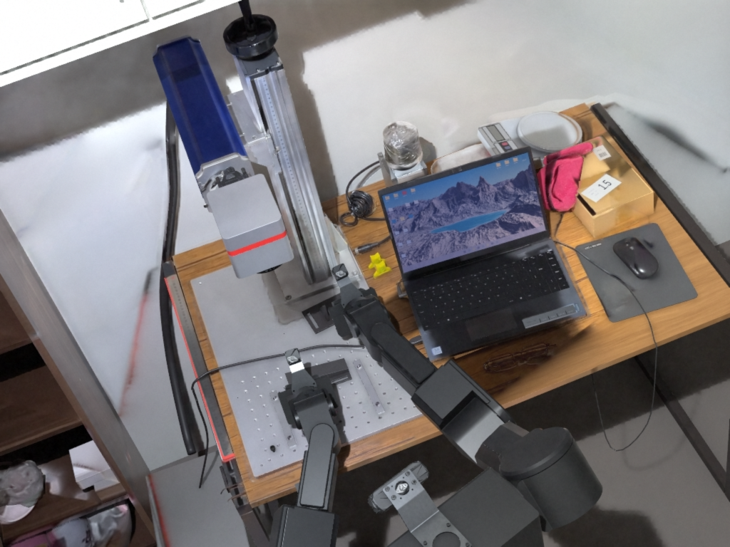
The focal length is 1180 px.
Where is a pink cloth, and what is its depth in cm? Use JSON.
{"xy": [560, 186], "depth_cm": 246.6}
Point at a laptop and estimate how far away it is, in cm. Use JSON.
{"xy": [454, 236], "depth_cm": 244.5}
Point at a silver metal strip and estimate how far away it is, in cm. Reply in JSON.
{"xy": [371, 393], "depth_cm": 228.4}
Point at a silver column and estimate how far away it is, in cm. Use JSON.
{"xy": [326, 250], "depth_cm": 243.5}
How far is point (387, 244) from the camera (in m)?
2.566
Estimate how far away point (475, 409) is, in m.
2.087
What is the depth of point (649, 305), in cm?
231.9
